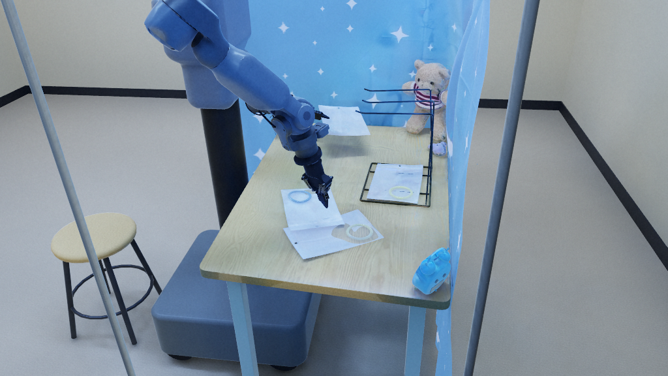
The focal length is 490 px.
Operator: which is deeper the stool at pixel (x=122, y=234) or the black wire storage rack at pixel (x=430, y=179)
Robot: The stool.
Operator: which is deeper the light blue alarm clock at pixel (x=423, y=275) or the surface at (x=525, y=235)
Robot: The surface at (x=525, y=235).
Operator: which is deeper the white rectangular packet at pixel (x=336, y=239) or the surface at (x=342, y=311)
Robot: The surface at (x=342, y=311).
